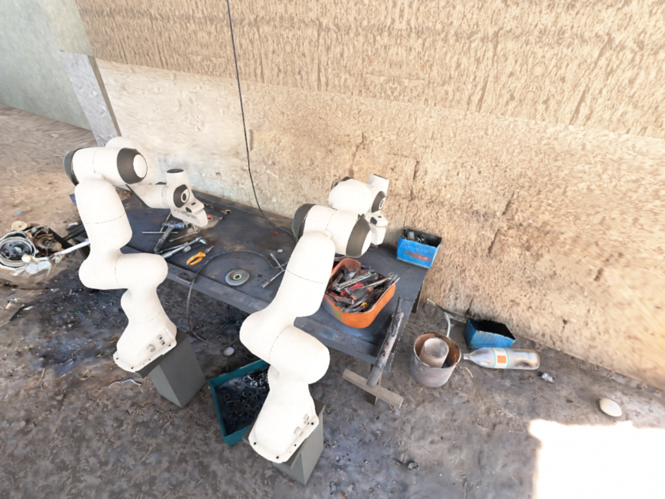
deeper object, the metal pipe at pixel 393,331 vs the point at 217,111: the point at 217,111
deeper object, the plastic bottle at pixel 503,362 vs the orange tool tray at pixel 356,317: the plastic bottle
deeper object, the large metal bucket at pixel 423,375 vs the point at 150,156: the large metal bucket at pixel 423,375
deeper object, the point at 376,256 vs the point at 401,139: the point at 376,256
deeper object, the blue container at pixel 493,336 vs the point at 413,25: the blue container at pixel 493,336
